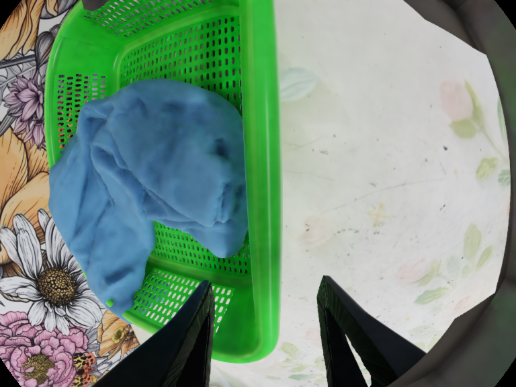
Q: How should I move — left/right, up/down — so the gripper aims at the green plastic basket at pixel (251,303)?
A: 0.010 m left / 0.110 m down
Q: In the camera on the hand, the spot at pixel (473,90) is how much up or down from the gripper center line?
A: 0.126 m up
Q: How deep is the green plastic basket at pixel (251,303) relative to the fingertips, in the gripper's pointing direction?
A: 0.063 m
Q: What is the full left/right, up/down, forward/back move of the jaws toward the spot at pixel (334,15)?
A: 0.067 m right / 0.168 m up / 0.127 m forward
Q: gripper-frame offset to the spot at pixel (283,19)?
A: 0.021 m right / 0.162 m up / 0.139 m forward
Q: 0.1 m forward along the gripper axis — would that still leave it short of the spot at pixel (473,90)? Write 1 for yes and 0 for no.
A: 0
